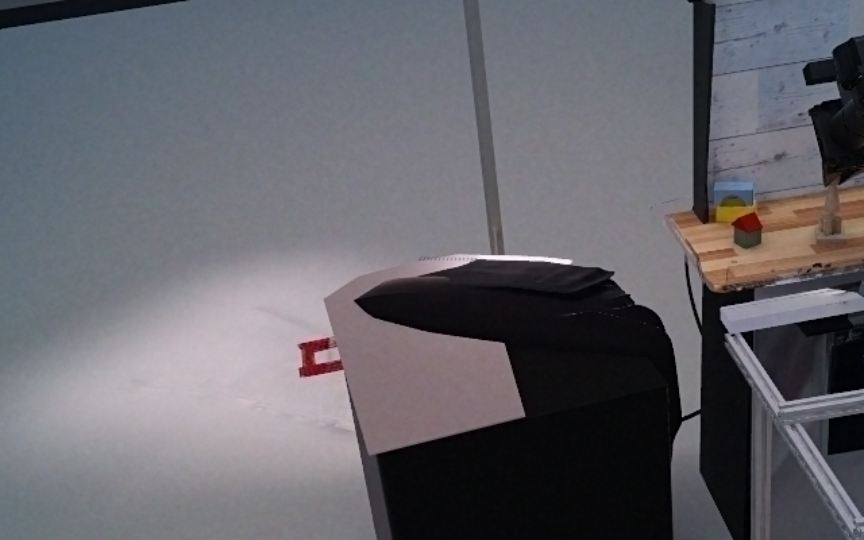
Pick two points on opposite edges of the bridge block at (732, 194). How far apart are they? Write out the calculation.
Real size ~ 6.3 cm
Endpoints: (712, 194), (754, 194)
Size in the image = 754 - 712 = 42 px
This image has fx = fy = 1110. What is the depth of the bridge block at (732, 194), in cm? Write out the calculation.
Depth = focal length * real size / size in the image = 1110 * 6.3 / 42 = 166.5 cm
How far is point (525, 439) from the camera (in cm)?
147.1
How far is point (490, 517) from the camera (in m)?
1.517
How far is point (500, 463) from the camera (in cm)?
148.0
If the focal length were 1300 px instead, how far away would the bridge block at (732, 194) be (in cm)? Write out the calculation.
Depth = focal length * real size / size in the image = 1300 * 6.3 / 42 = 195.0 cm
